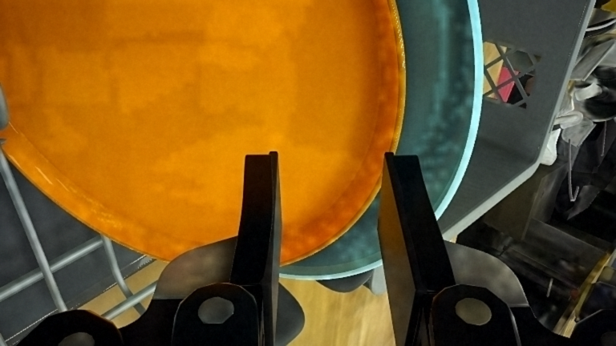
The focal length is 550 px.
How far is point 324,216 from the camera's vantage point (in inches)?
7.59

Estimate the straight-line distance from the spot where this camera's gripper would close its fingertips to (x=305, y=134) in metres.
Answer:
0.059

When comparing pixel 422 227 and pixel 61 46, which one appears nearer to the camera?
pixel 422 227

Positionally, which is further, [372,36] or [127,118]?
[127,118]

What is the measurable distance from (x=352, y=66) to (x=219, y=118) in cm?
5.2

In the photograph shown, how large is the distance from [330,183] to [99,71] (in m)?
0.090

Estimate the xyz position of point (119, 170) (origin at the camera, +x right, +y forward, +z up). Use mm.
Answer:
(-75, 218, 1)

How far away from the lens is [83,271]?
1.036 ft

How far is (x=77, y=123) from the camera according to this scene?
0.693 ft

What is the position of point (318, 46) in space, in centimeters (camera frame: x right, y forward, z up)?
(0.3, 15.8, 3.7)

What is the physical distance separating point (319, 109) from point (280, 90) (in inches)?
0.54

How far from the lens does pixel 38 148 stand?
228mm

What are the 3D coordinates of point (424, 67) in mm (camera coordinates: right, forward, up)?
(35, 162, 31)

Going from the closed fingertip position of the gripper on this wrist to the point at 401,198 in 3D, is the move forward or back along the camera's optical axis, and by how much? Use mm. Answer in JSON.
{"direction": "back", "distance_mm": 19}

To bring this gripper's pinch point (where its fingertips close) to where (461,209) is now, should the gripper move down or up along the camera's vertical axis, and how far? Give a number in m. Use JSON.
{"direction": "down", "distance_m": 0.028}

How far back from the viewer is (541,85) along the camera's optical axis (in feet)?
1.752

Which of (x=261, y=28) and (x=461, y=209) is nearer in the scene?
(x=261, y=28)

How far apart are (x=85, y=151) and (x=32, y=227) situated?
54mm

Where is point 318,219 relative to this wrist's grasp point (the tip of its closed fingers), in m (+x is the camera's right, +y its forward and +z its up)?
(-0.002, 0.074, -0.012)

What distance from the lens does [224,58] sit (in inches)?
6.73

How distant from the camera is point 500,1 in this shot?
1.743 ft

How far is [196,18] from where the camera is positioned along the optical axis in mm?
166

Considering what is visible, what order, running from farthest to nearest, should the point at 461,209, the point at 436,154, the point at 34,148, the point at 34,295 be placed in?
1. the point at 461,209
2. the point at 34,295
3. the point at 34,148
4. the point at 436,154

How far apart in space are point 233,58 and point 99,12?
0.158 feet

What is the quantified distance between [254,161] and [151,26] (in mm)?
86

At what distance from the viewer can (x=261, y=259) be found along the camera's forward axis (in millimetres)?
88

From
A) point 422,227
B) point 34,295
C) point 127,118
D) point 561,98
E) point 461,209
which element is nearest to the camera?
point 422,227
